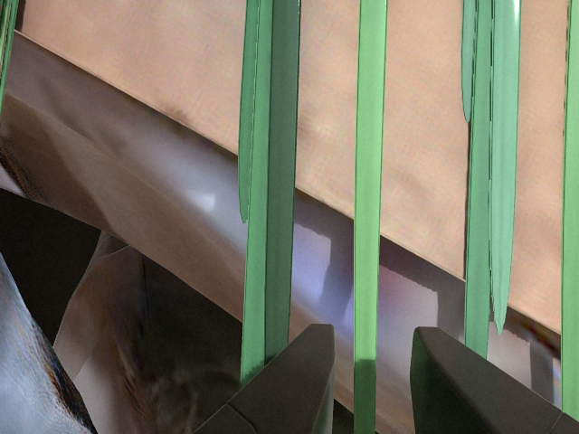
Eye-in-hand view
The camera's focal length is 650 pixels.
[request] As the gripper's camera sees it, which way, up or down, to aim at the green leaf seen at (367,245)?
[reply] Up
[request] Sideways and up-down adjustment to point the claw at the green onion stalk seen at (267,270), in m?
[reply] Left 0.019 m and up 0.007 m
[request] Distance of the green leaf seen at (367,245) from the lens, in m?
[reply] 0.129 m
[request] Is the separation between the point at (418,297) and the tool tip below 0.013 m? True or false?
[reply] False
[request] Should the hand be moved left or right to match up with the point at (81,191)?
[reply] Left
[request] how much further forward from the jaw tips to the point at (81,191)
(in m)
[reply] 0.160 m
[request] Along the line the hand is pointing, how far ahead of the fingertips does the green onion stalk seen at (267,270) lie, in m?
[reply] 0.020 m
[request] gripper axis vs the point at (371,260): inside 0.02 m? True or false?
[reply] True
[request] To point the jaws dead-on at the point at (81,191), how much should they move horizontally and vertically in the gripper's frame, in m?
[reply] Left 0.108 m and down 0.016 m
